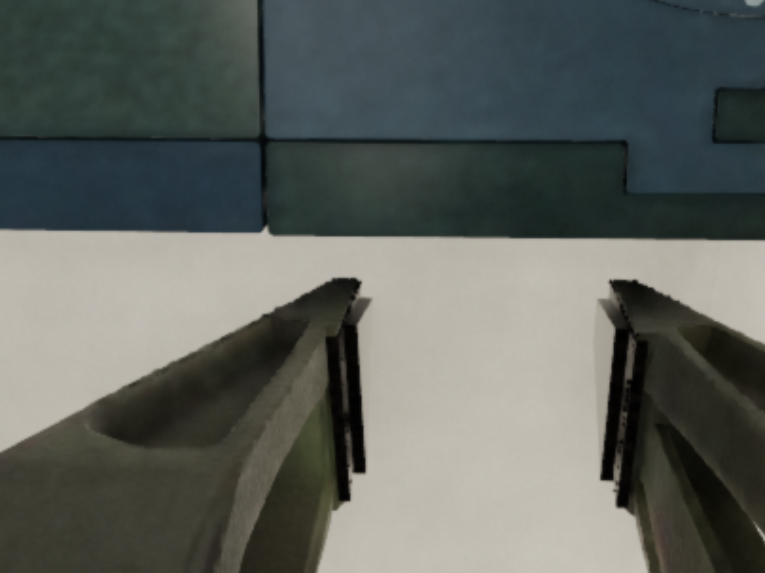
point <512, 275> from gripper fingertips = 6 cm
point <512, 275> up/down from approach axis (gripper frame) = 2 cm down
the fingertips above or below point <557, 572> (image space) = Above
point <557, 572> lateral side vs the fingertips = Right
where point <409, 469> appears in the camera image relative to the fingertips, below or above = Below
